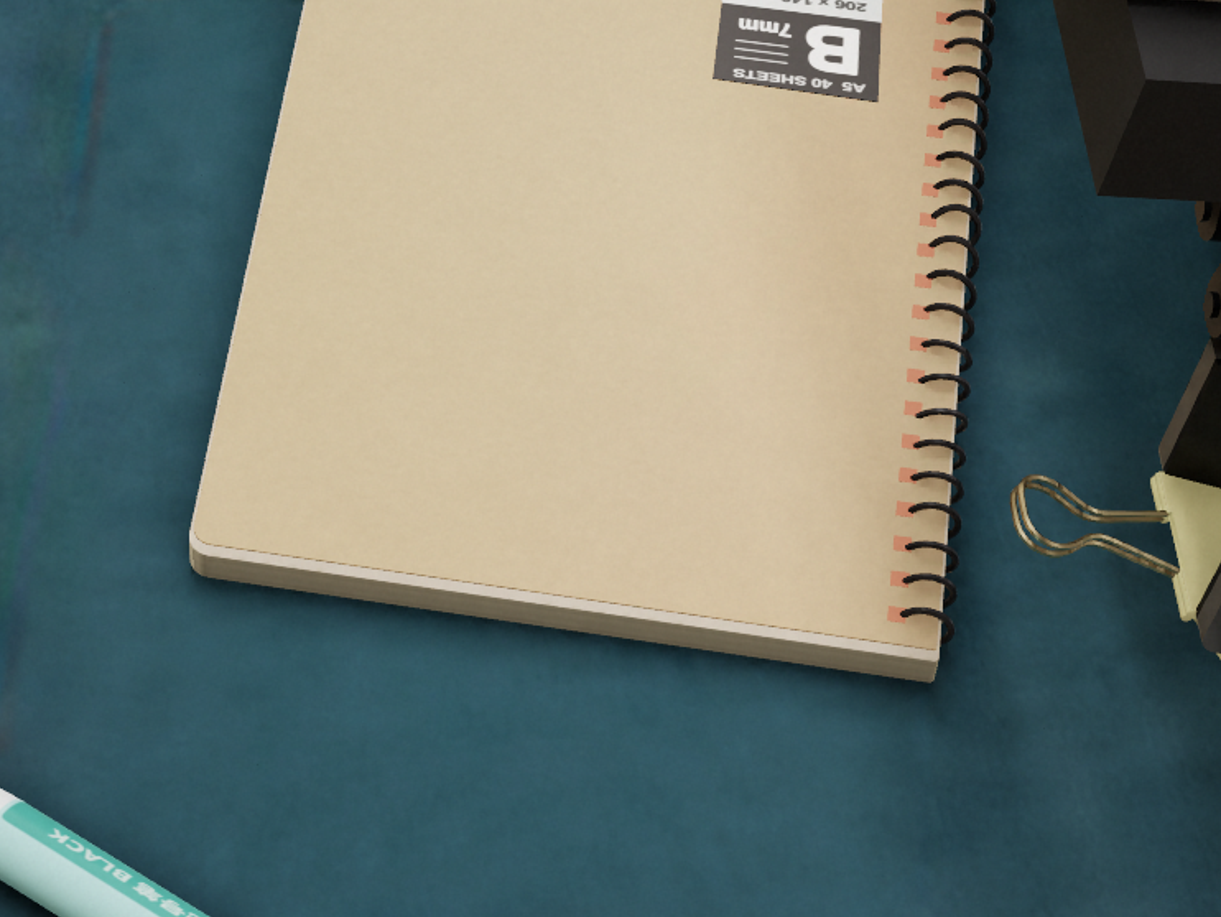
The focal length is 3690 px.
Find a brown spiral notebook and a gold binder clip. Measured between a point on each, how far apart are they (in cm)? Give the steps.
Brown spiral notebook: pixel (746, 315), depth ≈ 76.1 cm
Gold binder clip: pixel (1198, 545), depth ≈ 69.0 cm
Offset in the image plane ≈ 9.3 cm
Depth offset = 76.1 - 69.0 = 7.1 cm
Total distance = √(offset in the image plane² + depth offset²) = √(9.3² + 7.1²) = 11.7 cm
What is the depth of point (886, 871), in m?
0.689
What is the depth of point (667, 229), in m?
0.774
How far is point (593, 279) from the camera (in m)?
0.764
